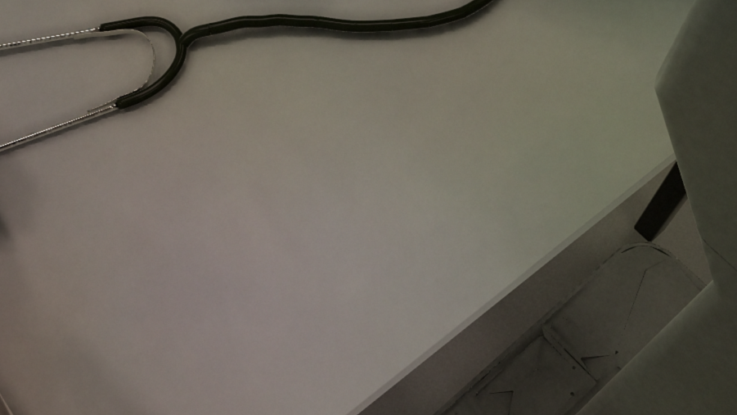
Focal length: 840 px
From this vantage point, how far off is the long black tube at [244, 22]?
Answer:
23 in.
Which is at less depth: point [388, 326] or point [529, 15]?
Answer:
Point [388, 326].
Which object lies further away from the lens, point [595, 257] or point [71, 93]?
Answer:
Point [595, 257].
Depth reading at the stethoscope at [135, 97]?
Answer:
22 in.
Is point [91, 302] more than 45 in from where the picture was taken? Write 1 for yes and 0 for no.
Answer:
0
